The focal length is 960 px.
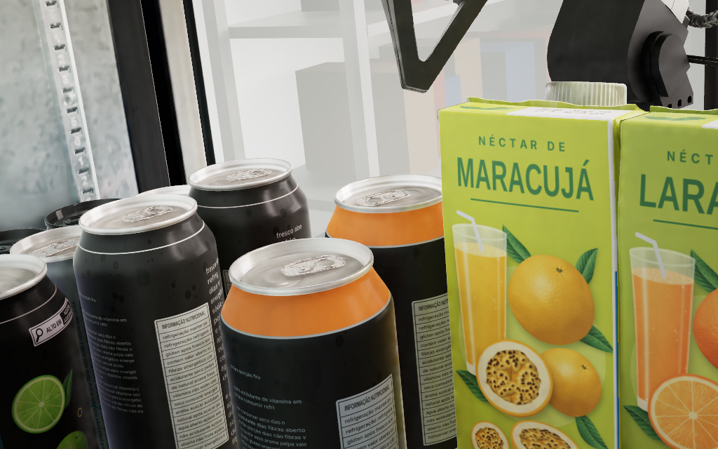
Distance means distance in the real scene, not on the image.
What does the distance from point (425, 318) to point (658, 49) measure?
12.29 inches

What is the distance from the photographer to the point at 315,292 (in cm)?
33.3

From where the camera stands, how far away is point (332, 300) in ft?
1.100

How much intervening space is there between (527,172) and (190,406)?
7.74 inches

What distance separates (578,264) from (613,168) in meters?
0.039

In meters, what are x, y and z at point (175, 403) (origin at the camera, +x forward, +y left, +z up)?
(0.439, 0.084, -0.082)

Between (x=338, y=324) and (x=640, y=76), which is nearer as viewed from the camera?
(x=338, y=324)

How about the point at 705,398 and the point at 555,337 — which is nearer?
the point at 705,398

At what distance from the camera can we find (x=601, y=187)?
1.097 ft

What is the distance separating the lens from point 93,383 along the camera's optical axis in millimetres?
483

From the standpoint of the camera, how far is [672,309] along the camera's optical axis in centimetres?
33.2

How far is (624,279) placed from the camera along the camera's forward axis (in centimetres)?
34.0

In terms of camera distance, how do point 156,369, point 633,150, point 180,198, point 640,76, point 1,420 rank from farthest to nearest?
point 640,76 > point 180,198 > point 156,369 > point 1,420 > point 633,150

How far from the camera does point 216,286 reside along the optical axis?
1.467 feet

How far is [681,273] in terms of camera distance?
32.5cm

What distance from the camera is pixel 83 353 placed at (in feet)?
1.564

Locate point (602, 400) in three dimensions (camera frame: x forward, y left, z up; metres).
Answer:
(0.359, -0.091, -0.066)

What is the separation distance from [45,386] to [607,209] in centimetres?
22.0

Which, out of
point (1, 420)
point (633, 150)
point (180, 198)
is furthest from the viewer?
point (180, 198)

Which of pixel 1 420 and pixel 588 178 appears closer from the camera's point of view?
pixel 588 178

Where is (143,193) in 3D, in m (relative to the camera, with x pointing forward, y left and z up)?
(0.560, 0.126, 0.018)

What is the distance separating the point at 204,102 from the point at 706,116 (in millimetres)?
434
